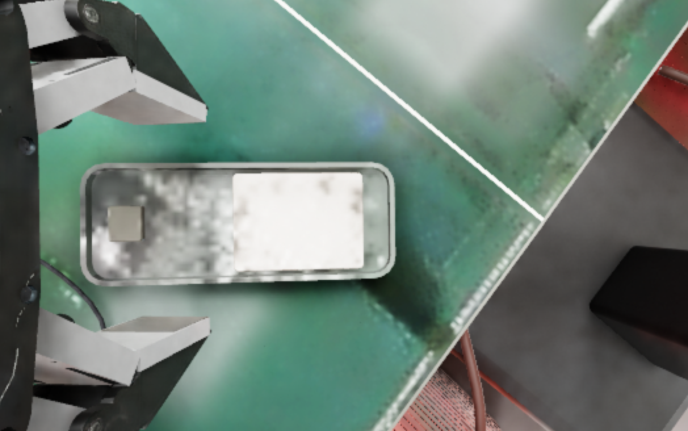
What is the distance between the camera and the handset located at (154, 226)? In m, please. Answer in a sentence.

In this image, the depth of the handset located at (154, 226) is roughly 0.174 m.

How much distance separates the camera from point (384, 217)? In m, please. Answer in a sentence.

The camera is separated from point (384, 217) by 0.173 m.

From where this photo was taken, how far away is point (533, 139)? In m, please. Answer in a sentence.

The range from the camera to point (533, 139) is 0.182 m.

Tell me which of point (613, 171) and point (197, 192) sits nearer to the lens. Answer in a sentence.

From the camera's viewpoint, the closer of point (613, 171) and point (197, 192) is point (197, 192).

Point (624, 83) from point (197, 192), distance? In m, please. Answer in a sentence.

From point (624, 83) to point (197, 192) it is 0.195 m.

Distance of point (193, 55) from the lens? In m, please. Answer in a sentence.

Looking through the camera, point (193, 55) is about 0.184 m away.

